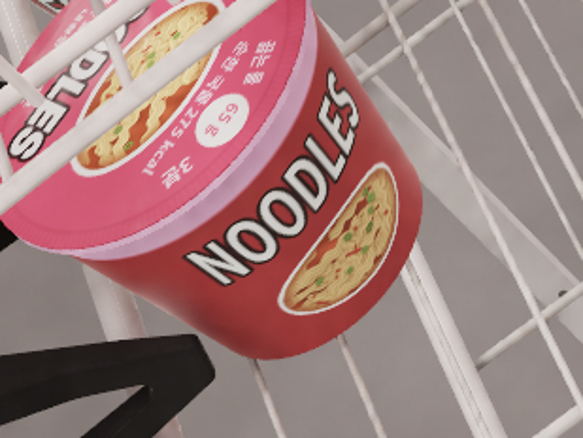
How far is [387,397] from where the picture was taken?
1.773 m

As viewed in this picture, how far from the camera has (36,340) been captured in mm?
1959

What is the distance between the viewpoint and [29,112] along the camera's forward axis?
898 millimetres

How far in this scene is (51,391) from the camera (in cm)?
86.5

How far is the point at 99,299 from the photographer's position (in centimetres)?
95.1

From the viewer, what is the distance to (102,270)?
87.8cm

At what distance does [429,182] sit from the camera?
1.442 meters

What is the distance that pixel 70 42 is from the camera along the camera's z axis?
1.698 ft

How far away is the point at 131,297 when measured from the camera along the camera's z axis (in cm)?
95.0
